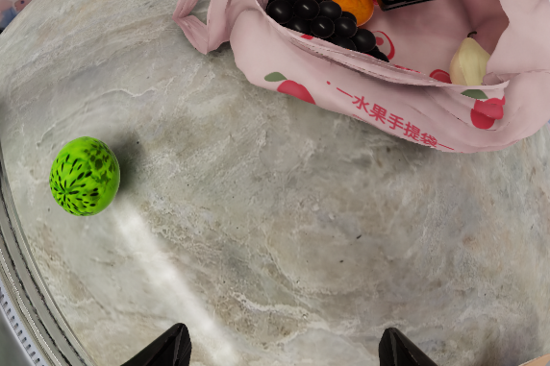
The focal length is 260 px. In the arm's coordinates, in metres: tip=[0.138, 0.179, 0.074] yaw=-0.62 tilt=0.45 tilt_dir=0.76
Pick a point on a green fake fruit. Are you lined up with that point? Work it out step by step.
Green fake fruit: at (71, 185)
Where the gripper would land: (273, 275)
Error right in the image: about -0.153 m
Error up in the image: about 0.069 m
Image right, in the arm's axes = (cos(yaw), sin(yaw)) = (cos(-0.62), sin(-0.62)) = (0.814, -0.581)
Image up, in the arm's axes = (-sin(yaw), cos(yaw)) = (0.581, 0.814)
Move = error right * image right + error up * image up = -0.153 * (0.814, -0.581) + 0.069 * (0.581, 0.814) = (-0.084, 0.145) m
Goal = tip + move = (0.138, 0.179) + (-0.084, 0.145) = (0.054, 0.324) m
Distance to move = sqrt((-0.084)^2 + 0.145^2) = 0.168 m
Lined up (within 0.02 m)? 0.168 >= 0.02, so no
